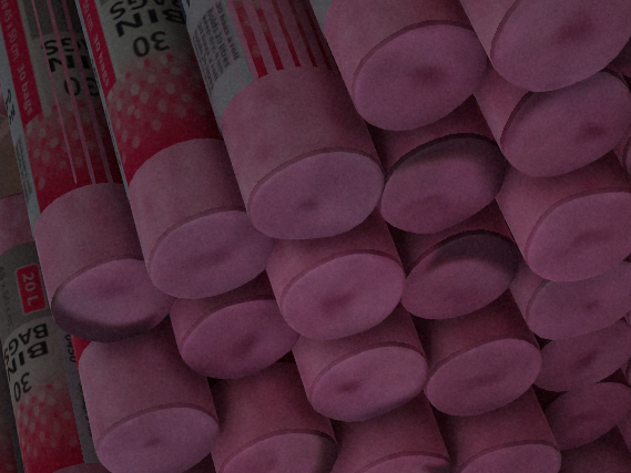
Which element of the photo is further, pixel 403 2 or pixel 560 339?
pixel 560 339

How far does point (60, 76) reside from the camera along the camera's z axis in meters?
0.375

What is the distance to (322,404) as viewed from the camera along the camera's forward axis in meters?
0.356

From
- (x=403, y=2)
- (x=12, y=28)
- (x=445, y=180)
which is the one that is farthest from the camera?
(x=12, y=28)

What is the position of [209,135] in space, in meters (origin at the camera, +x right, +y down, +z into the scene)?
(-0.022, -0.021, 0.338)

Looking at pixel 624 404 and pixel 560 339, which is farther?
pixel 624 404

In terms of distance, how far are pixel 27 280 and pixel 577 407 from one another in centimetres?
16.6

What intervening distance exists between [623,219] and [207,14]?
0.322ft

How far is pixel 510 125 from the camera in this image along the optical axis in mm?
307

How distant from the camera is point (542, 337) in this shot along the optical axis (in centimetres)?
35.8

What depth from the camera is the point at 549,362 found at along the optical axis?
0.372 metres

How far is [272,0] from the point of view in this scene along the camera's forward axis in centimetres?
34.0

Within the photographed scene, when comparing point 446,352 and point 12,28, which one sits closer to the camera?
point 446,352

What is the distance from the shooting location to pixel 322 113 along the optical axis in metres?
0.319

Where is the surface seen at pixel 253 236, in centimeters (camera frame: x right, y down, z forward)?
(-1.3, 0.0, 33.3)

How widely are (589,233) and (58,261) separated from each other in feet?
0.370

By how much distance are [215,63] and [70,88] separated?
0.165 feet

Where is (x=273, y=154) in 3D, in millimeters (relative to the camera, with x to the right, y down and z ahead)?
(-8, -16, 315)

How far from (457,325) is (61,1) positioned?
12.7cm

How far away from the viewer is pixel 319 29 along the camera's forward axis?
340 millimetres

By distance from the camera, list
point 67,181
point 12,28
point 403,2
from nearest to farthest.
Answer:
point 403,2 → point 67,181 → point 12,28

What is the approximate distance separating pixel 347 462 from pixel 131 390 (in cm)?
5.2

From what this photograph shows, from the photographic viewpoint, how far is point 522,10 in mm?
282
